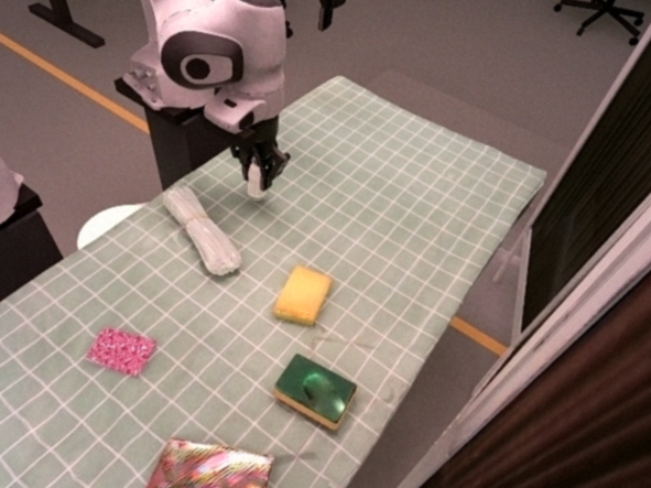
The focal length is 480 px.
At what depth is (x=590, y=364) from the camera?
0.44 meters

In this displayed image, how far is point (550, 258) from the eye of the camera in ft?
4.26

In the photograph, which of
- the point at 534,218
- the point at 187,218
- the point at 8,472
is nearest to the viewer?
the point at 8,472

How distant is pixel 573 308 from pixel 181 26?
1.922ft

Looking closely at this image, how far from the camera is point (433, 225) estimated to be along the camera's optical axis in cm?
94.8

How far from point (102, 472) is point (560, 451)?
0.54 meters

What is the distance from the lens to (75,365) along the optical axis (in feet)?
2.28

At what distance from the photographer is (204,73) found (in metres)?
0.65

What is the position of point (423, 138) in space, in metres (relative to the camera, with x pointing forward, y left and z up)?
(1.131, -0.232, 0.251)

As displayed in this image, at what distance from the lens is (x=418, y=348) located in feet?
2.50

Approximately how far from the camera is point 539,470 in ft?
1.55

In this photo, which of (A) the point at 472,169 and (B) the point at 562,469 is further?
(A) the point at 472,169

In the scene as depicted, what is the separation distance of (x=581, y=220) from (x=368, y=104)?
23.60 inches

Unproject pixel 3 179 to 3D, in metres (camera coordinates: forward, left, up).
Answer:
(0.829, 0.562, 0.114)

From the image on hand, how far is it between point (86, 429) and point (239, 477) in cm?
22.6

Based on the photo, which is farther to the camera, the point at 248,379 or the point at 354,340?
the point at 354,340

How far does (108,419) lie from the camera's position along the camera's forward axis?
652 mm
